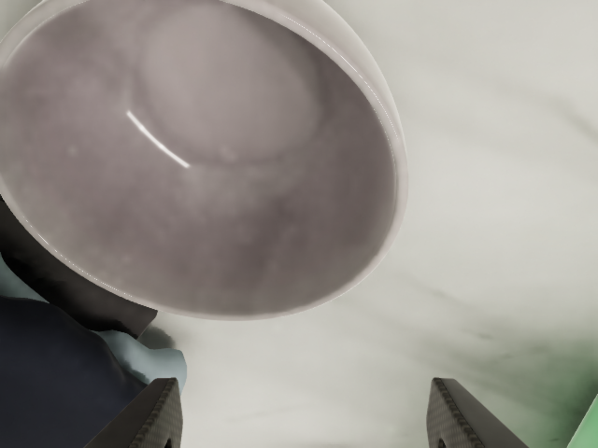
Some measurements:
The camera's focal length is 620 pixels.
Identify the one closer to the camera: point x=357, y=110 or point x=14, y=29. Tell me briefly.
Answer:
It looks like point x=14, y=29 is nearer.
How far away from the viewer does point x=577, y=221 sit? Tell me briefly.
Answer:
I'd say 23.2 cm.
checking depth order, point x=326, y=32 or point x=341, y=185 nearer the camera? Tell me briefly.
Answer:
Closer: point x=326, y=32
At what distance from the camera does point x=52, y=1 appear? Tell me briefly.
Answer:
13.3 cm.
